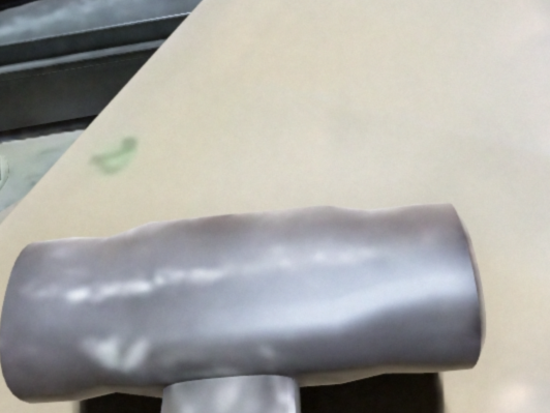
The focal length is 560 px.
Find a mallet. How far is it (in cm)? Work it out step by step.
Position in the image: (234, 359)
Edges: (34, 403), (477, 360)
Size in pixels = √((477 − 34)² + (403 − 360)²) = 445 px
Real size ≈ 8.8 cm
Depth = focal length × real size / size in pixels = 560 × 8.8 / 445 = 11.1 cm
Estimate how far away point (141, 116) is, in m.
0.191
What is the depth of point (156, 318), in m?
0.104
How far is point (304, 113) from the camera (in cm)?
18.6
